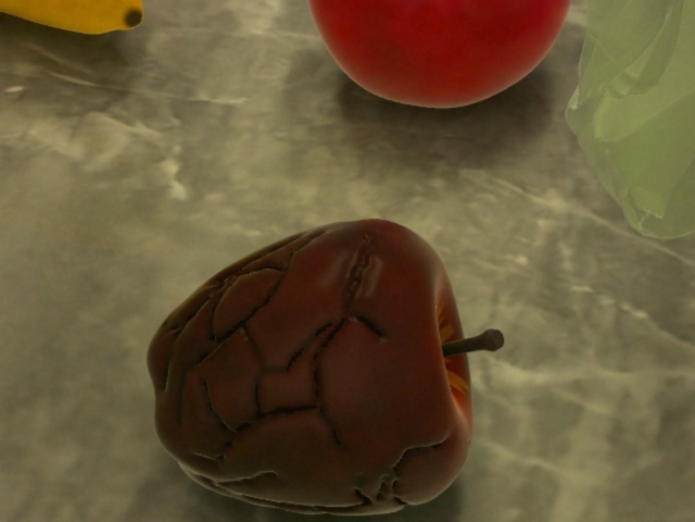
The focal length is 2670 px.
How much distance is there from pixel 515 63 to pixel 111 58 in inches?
4.61

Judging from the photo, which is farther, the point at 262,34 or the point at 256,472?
the point at 262,34

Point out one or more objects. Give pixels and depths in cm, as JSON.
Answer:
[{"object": "dark red brown fruit", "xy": [365, 373], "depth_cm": 54.7}]

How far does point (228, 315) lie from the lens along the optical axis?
22.02 inches

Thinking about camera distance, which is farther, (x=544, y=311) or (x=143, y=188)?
(x=143, y=188)

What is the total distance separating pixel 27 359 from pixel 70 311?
2.0 cm

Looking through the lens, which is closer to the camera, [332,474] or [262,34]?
[332,474]

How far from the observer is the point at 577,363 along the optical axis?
2.062ft

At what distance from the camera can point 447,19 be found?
672 millimetres

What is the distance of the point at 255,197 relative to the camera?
68.3 centimetres

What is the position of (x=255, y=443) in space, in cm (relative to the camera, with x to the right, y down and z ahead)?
(-1.9, 3.8, 55.5)

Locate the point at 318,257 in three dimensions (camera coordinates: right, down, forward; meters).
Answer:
(-0.006, -0.001, 0.558)

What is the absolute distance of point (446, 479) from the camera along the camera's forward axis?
569 mm

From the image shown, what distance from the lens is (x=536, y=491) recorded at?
0.594 metres

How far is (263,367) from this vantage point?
553 mm

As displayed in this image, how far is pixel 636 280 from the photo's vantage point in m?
0.653

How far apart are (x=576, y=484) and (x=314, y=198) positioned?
12.4 centimetres
